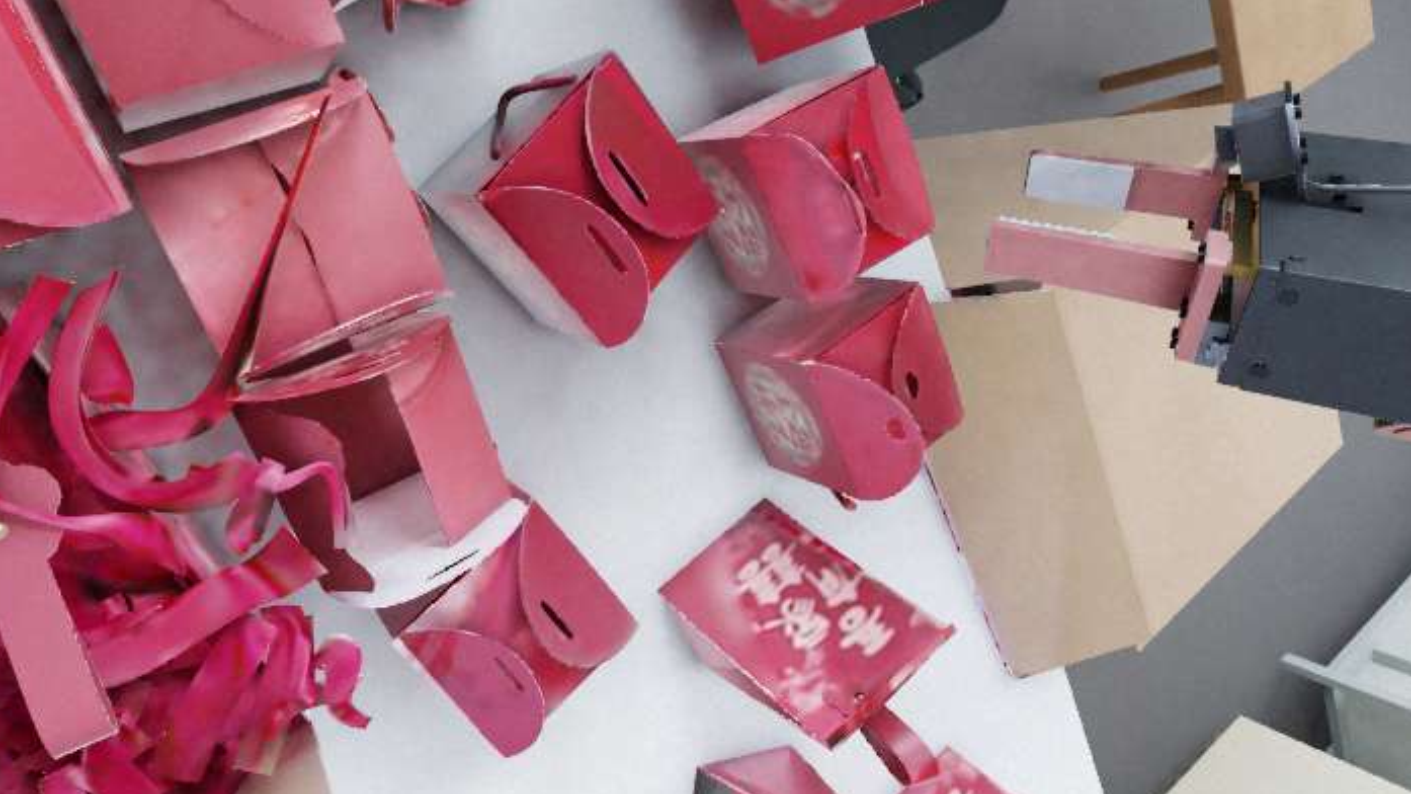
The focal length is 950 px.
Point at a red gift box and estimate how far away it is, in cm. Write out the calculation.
Location: (594, 193)
Edge pixels: (498, 102), (663, 278)
Size in pixels = sqrt((663 - 498)^2 + (278 - 102)^2) = 241 px
Real size ≈ 11.0 cm
Depth = focal length * real size / size in pixels = 950 * 11.0 / 241 = 43.4 cm
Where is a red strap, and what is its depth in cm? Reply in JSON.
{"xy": [57, 679], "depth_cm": 28.3}
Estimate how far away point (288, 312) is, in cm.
36.3
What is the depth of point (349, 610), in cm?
48.7
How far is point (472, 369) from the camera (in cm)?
49.7
